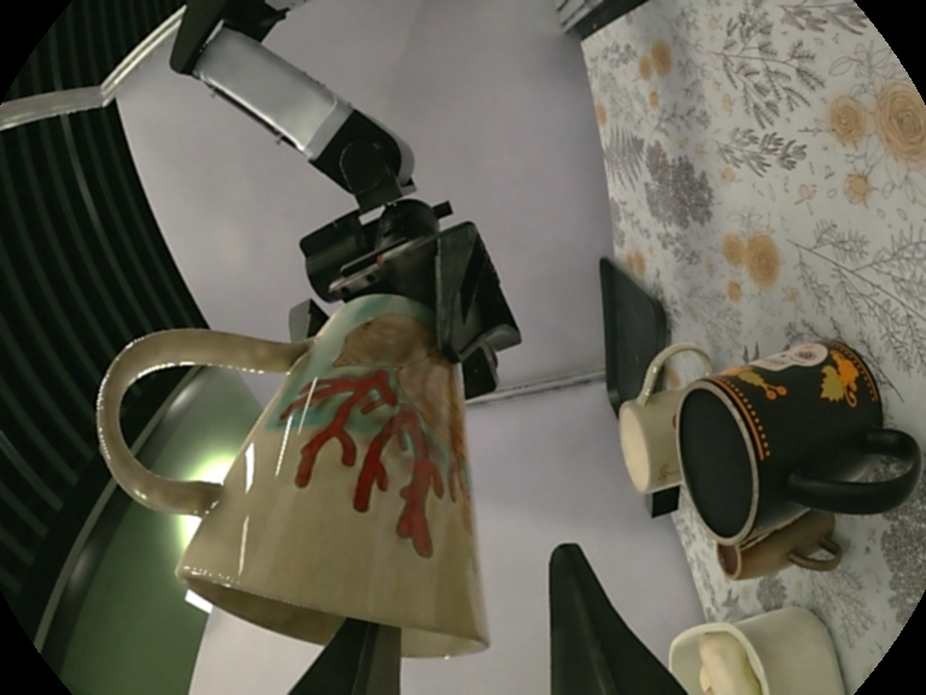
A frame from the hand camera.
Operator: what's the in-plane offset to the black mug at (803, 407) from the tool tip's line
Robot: right by 166 mm, up by 26 mm
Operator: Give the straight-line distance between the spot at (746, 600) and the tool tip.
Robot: about 406 mm
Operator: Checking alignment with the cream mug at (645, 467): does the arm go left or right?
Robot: right
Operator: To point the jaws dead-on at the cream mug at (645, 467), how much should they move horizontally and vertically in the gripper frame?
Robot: right by 176 mm, down by 121 mm
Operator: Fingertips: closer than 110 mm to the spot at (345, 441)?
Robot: yes
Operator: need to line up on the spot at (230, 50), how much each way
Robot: left by 211 mm, up by 278 mm
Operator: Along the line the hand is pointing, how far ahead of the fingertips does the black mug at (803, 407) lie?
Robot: about 39 mm
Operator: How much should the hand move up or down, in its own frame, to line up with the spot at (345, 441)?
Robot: up by 43 mm
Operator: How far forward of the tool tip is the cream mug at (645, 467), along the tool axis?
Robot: about 188 mm
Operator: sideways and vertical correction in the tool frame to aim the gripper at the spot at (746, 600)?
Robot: right by 312 mm, down by 251 mm
